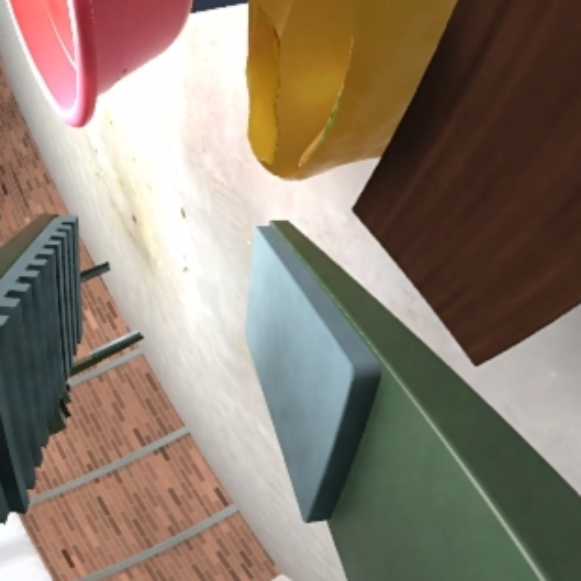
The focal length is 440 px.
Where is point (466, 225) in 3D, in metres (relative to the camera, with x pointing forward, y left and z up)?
(0.374, -0.157, 0.049)

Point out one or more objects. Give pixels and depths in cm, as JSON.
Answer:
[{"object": "low wooden stool", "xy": [501, 197], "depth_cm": 33.1}]

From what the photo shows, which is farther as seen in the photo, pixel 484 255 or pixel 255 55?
pixel 255 55

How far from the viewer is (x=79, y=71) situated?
294 mm

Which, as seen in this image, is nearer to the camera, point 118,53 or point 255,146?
point 118,53

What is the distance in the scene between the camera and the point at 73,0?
234 mm

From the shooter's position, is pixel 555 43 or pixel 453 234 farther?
pixel 453 234

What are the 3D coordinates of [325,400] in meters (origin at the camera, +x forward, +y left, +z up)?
(0.045, -0.004, -0.011)

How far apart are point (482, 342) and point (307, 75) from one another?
0.379m

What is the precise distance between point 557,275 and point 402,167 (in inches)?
6.83

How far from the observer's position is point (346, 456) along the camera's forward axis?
0.044m

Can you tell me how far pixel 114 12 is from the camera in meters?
0.282

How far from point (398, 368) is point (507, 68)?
314 millimetres

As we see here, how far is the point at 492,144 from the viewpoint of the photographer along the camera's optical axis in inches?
12.31

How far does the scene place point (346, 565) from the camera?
0.043 metres

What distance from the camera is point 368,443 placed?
42mm

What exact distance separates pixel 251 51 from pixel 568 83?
30.6 cm

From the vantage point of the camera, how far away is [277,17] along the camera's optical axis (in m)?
0.418
